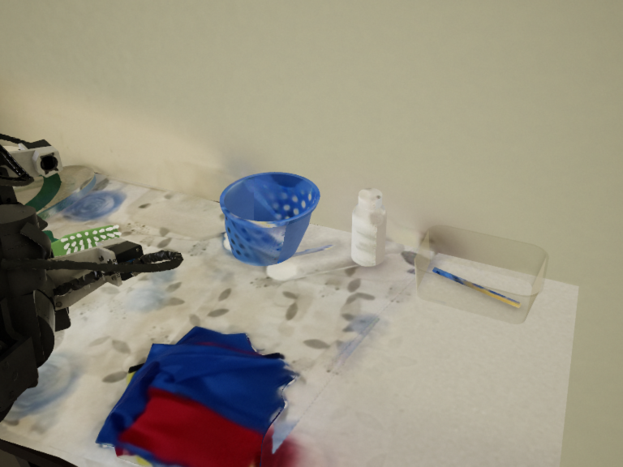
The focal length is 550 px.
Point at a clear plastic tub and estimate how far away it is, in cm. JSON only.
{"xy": [513, 263], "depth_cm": 72.5}
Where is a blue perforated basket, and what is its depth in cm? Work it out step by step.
Location: (257, 206)
Edges: (225, 228), (315, 208)
Apparent size = √((315 - 225)² + (228 - 208)²) = 92 px
True size ≈ 12.7 cm
Depth = focal length × true size / apparent size = 550 × 12.7 / 92 = 75.9 cm
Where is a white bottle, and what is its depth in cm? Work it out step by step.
Location: (371, 232)
Edges: (368, 266), (370, 188)
Apparent size = √((370 - 368)² + (266 - 188)²) = 78 px
True size ≈ 10.9 cm
Depth = focal length × true size / apparent size = 550 × 10.9 / 78 = 76.9 cm
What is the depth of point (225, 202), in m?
0.776
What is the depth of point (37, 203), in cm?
86.0
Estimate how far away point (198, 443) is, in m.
0.527
